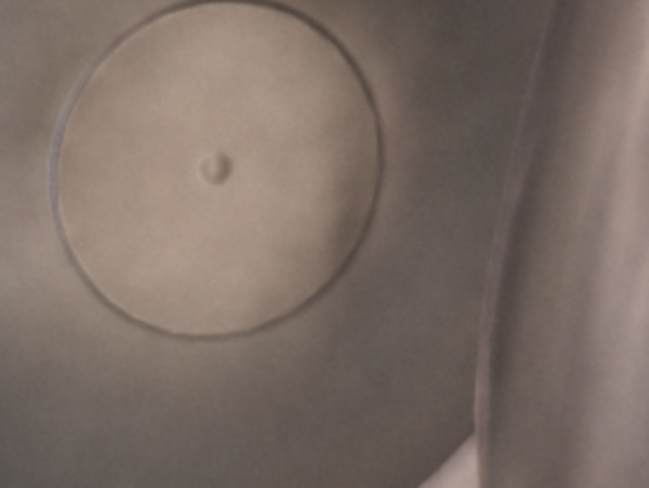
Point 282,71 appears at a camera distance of 44.5 cm.
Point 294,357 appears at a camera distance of 43.3 cm.
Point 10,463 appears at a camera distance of 42.7 cm.
